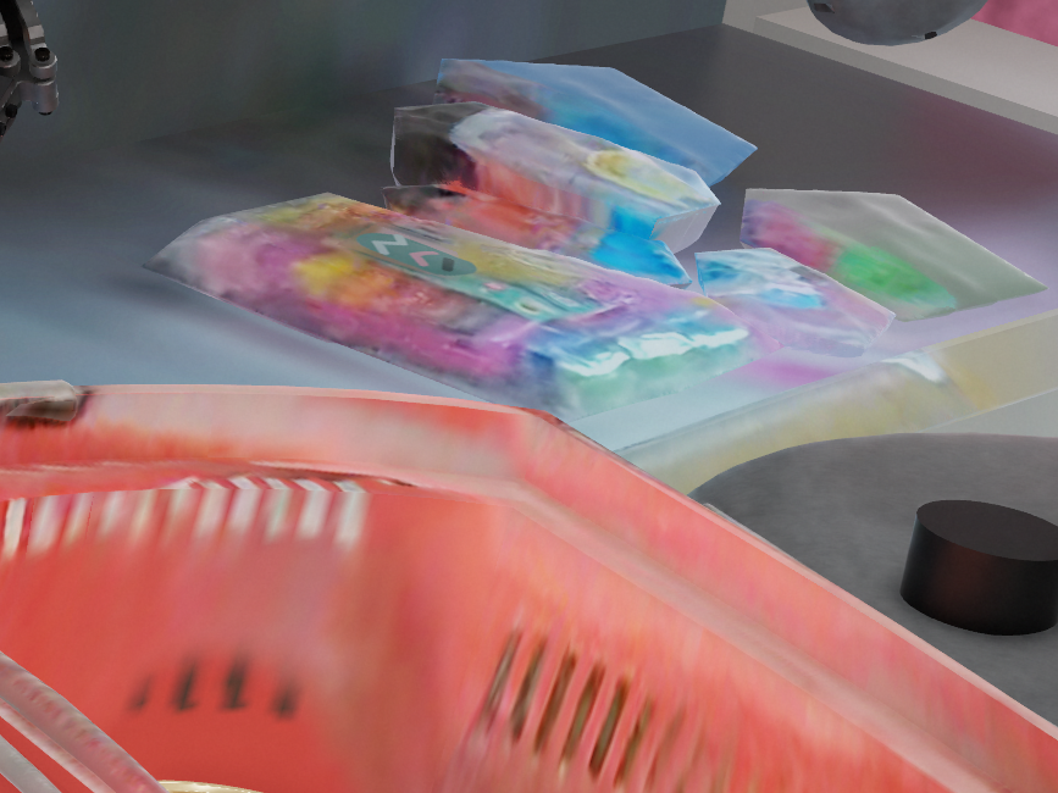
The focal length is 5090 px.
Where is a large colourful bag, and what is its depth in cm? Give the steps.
Pixel: (475, 294)
Edges: (179, 236), (712, 378)
Span in pixels = sqrt((712 - 179)**2 + (378 - 236)**2) = 552 px
Actual span ~ 24.7 cm
Depth = focal length * actual span / span in pixels = 5090 * 24.7 / 552 = 227.8 cm
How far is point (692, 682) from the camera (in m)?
1.708
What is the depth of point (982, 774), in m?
1.618
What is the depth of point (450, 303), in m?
2.240
